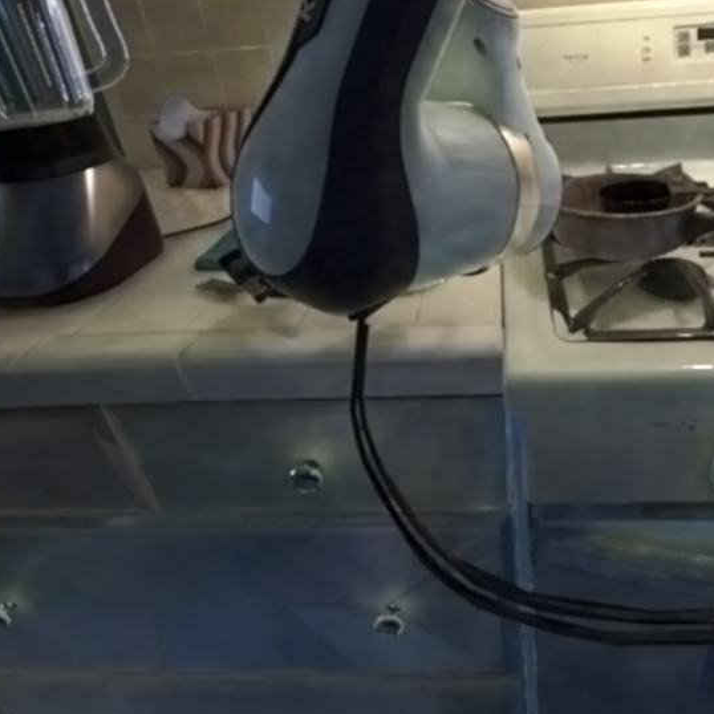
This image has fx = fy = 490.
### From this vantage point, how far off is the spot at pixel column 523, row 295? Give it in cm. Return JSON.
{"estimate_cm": 45.7}

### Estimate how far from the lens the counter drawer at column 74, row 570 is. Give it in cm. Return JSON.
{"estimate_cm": 72.9}

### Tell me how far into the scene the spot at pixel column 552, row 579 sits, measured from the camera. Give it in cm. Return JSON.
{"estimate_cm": 46.7}

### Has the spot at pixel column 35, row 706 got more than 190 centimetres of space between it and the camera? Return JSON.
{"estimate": false}

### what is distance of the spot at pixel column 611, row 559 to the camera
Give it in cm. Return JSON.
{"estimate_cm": 41.3}

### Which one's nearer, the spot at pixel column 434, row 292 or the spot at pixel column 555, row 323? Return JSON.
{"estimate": "spot at pixel column 555, row 323"}

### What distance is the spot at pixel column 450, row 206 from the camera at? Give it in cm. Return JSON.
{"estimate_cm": 19.7}

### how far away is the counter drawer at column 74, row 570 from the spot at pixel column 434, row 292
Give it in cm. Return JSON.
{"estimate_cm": 52.9}

